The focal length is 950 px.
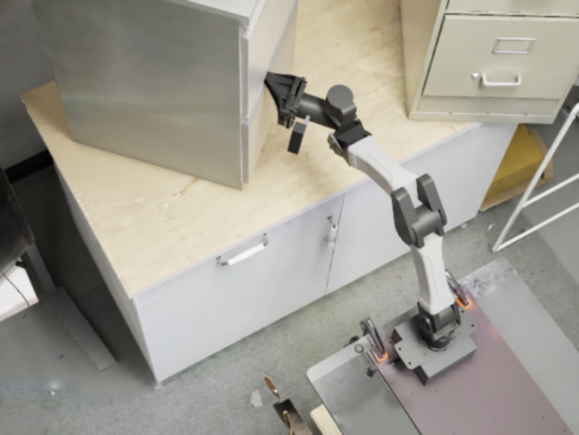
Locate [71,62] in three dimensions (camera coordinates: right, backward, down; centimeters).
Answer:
(-47.7, -208.0, -34.0)

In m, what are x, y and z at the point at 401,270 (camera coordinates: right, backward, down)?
(0.383, -3.255, 0.181)

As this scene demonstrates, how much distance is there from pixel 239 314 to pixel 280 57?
2.858 ft

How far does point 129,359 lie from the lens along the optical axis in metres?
3.07

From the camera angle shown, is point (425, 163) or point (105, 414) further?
point (105, 414)

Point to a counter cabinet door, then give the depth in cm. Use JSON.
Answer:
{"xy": [239, 288], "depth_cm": 263.3}

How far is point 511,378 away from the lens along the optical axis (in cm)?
224.9

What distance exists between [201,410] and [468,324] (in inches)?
43.58

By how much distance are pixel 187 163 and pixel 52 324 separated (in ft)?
3.51

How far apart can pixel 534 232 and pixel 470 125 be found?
3.237 feet

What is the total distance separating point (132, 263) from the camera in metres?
2.27

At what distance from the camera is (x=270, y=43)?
81.47 inches

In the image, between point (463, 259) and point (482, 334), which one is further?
point (463, 259)

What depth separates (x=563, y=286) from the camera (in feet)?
10.66

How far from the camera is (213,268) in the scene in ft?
7.93

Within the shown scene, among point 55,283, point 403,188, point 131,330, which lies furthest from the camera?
point 55,283

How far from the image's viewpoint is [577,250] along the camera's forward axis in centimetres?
331.6

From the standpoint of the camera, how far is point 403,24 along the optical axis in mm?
2580
